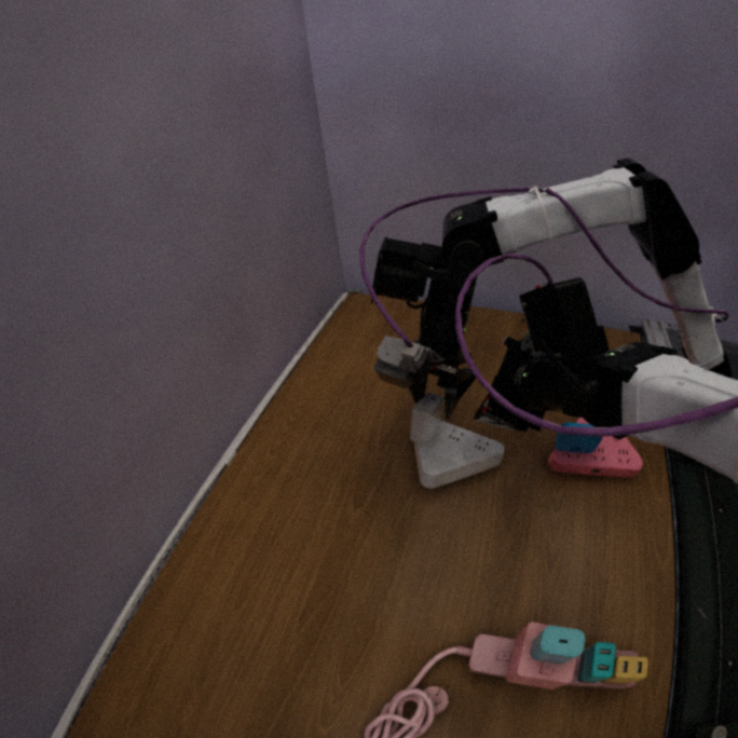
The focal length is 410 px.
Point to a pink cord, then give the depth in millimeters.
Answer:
(429, 697), 331 millimeters

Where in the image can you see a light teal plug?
(568, 648)

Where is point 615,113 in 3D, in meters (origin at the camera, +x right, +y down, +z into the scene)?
(0.462, -0.486, 0.577)

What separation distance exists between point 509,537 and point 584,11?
2.918 ft

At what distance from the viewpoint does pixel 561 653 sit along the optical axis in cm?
27.6

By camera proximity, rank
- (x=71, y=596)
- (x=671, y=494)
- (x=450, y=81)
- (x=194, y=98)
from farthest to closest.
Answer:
(x=450, y=81) → (x=671, y=494) → (x=194, y=98) → (x=71, y=596)

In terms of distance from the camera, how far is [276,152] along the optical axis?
67.1 centimetres

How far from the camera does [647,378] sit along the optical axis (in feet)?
0.796

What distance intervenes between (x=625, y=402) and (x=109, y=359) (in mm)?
528

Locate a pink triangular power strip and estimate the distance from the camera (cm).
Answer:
(601, 459), 53.3 cm

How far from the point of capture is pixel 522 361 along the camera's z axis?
17.84 inches

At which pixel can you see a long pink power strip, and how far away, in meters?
(494,663), 0.355 meters

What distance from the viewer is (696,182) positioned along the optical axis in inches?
23.07

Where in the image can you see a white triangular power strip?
[447, 463]

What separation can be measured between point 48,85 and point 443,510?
0.711 m

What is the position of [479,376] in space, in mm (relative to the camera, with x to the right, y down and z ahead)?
(81, 5, 294)

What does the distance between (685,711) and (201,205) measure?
92.8 centimetres

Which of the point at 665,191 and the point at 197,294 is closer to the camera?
the point at 665,191

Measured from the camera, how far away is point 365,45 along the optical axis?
2.113ft

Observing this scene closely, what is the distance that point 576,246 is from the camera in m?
0.786

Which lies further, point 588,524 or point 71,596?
point 588,524

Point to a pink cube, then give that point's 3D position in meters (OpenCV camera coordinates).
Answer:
[519, 666], at (0.145, 0.284, 0.305)

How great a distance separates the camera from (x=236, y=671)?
38.8 centimetres
